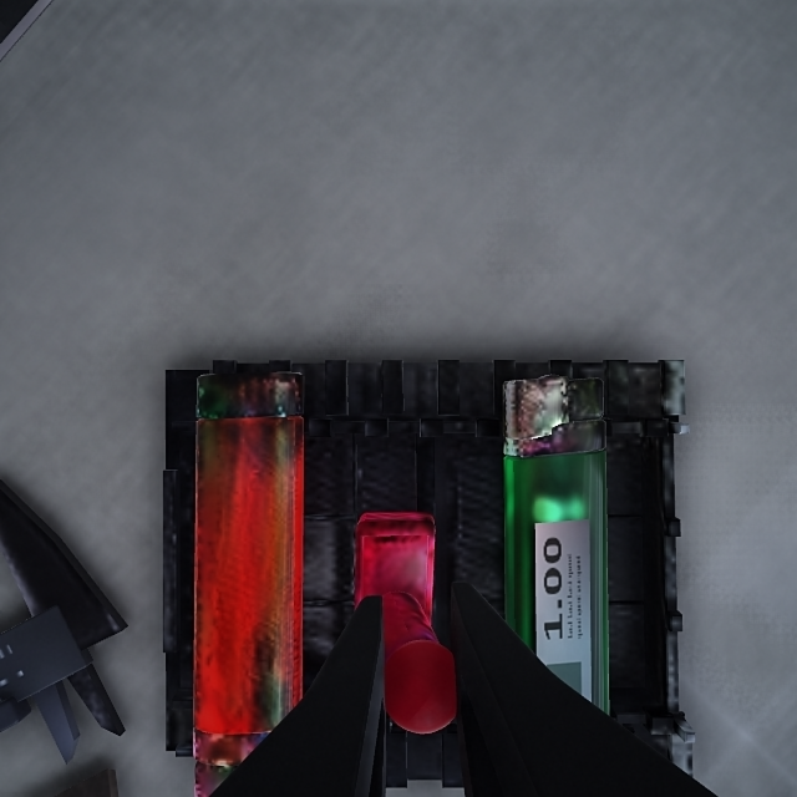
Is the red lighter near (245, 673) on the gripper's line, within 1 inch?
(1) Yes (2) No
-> 2
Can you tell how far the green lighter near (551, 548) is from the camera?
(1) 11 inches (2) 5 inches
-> 2
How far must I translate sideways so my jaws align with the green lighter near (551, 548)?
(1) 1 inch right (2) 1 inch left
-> 1
